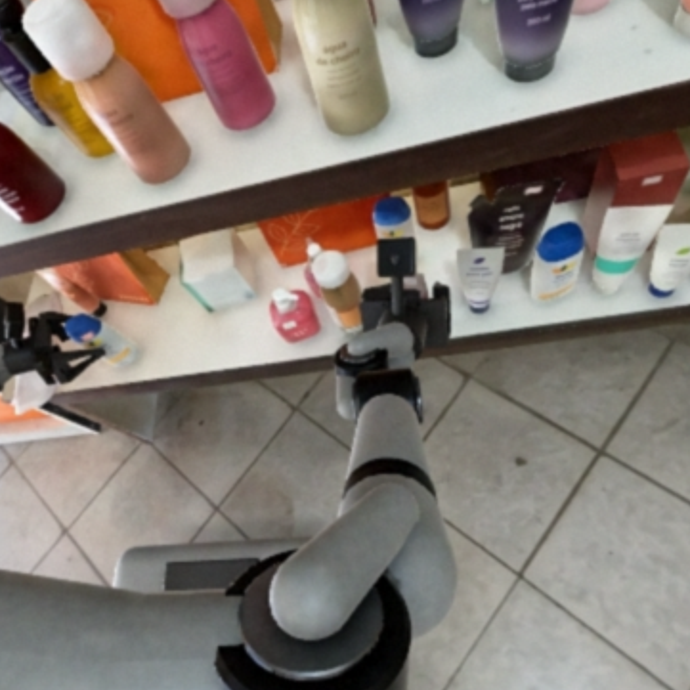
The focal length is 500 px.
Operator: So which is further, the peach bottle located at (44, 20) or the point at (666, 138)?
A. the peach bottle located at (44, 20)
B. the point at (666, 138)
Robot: B
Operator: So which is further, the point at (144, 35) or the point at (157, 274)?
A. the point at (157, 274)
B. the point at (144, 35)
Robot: A
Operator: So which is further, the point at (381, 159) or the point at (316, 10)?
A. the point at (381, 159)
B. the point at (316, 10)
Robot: A
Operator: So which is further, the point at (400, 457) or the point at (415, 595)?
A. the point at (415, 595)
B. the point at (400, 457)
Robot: B
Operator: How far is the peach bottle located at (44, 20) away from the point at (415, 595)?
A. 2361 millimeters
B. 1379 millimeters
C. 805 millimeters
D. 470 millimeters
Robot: D
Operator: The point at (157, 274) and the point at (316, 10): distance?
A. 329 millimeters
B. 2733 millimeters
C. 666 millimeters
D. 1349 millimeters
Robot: C
